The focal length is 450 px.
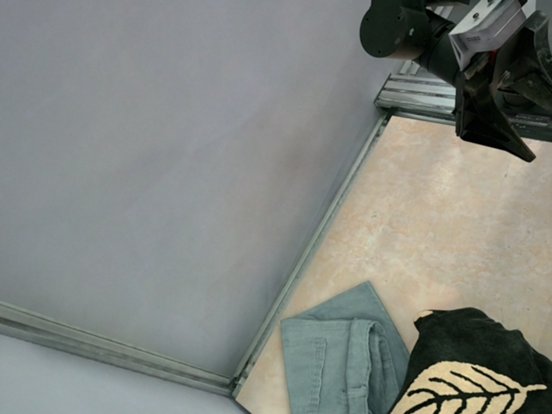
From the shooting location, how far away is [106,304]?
2.358ft

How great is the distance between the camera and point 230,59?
758 mm

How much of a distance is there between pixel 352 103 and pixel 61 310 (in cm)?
72.5

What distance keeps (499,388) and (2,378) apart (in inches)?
22.49

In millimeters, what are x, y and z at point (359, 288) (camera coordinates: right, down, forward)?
(159, 155, 858)

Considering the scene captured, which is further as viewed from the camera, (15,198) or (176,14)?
(176,14)

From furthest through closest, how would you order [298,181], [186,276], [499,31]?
[298,181], [186,276], [499,31]

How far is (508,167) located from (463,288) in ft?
0.808

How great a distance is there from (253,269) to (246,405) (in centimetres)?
26.5

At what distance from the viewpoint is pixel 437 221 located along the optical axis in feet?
2.795

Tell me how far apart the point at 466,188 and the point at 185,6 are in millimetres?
591

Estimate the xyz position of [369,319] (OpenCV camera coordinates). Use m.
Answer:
(0.171, 0.205, 0.819)

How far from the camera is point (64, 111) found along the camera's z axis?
0.595 metres

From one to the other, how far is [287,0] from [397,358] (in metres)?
0.660

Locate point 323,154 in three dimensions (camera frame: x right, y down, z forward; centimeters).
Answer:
(10.5, -11.6, 100.4)

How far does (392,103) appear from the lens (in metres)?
1.058

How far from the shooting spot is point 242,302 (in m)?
0.949

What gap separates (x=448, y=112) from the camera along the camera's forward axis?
965mm

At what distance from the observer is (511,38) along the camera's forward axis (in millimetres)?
446

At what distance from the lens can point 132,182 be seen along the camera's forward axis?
2.273 ft

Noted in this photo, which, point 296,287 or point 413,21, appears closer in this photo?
point 413,21

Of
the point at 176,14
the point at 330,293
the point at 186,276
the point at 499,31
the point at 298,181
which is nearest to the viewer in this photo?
the point at 499,31

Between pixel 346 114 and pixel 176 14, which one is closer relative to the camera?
pixel 176 14
